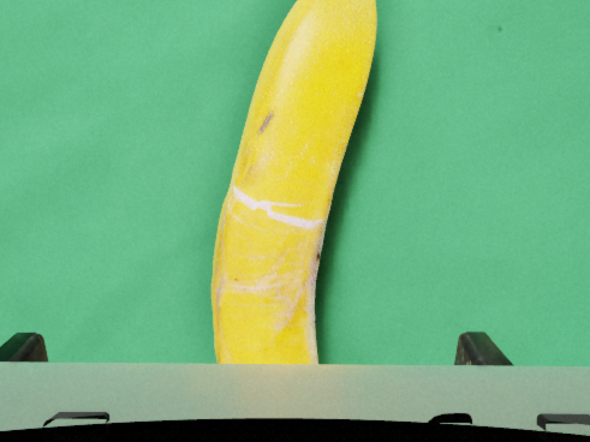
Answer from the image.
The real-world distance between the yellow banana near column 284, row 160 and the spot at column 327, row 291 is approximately 5 cm.
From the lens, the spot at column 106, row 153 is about 22 cm away.
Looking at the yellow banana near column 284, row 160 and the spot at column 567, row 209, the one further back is the spot at column 567, row 209.
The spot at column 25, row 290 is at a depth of 22 cm.
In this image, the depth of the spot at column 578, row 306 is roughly 22 cm.
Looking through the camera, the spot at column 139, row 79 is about 22 cm away.
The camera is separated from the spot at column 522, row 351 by 23 cm.
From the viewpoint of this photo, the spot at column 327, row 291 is 22 cm away.
